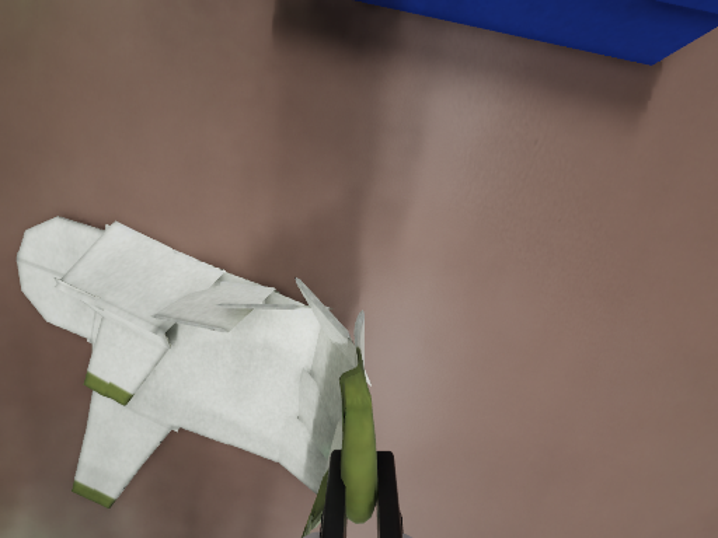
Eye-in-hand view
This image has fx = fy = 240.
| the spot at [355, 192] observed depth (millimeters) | 248 |
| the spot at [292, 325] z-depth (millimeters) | 260 |
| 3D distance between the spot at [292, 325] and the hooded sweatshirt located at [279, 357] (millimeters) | 47 |
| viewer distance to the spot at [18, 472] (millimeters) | 338 |
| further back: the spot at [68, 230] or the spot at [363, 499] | spot at [68, 230] |
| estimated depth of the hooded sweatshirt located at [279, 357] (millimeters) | 274 |
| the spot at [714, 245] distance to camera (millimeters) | 236 |
